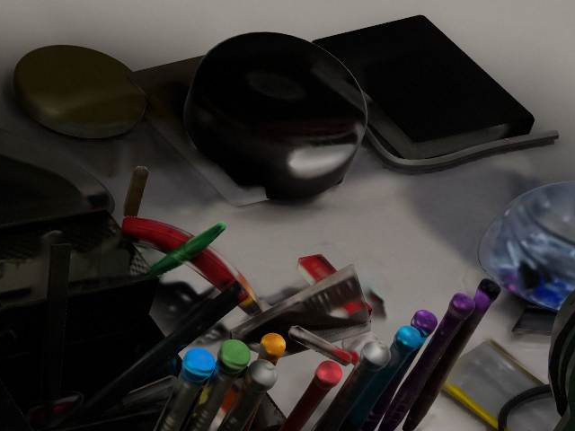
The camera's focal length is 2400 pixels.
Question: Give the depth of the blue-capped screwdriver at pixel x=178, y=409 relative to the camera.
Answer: approx. 1012 millimetres

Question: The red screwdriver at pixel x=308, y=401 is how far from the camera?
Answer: approx. 1030 millimetres

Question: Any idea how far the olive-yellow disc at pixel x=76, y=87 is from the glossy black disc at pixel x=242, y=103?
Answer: approx. 95 millimetres

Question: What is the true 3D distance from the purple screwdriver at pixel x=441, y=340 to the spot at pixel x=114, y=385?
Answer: approx. 165 millimetres

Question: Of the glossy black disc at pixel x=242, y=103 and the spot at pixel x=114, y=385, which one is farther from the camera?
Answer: the glossy black disc at pixel x=242, y=103

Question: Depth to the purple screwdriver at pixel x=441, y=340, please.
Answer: approx. 1129 millimetres

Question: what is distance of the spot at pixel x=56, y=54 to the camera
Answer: approx. 1356 millimetres

